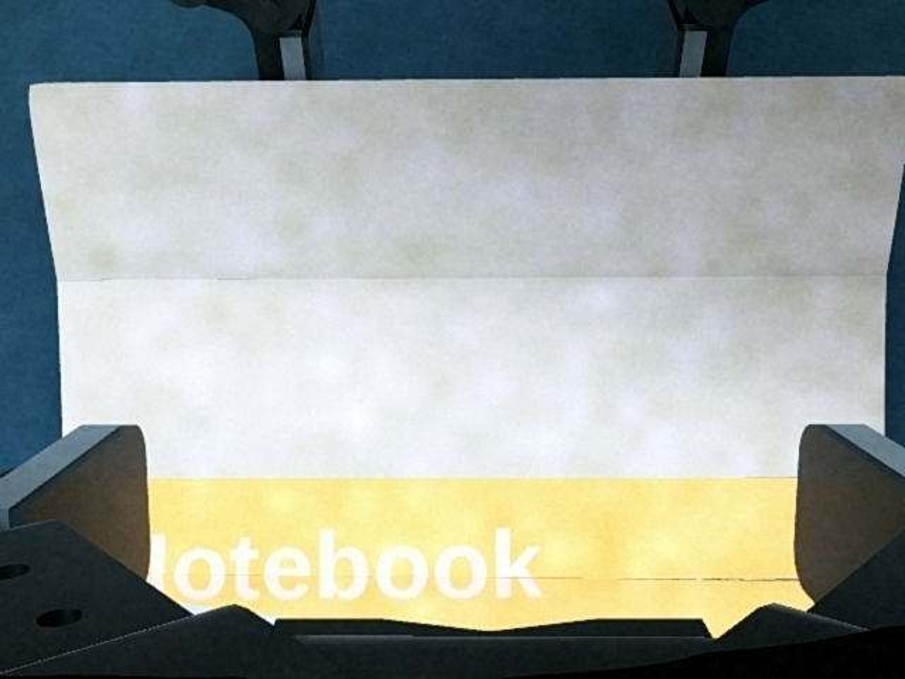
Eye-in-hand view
| range to the point at [788, 425] from gripper tips | 145 mm |
| the point at [844, 157] from gripper fingertips | 155 mm |
| wrist frame vert delta from the gripper's centerline to the point at [871, 102] | Up: 59 mm |
| left/right shift for the point at [871, 102] | Right: 97 mm |
| the point at [871, 102] ahead of fingertips along the gripper's axis | 113 mm |
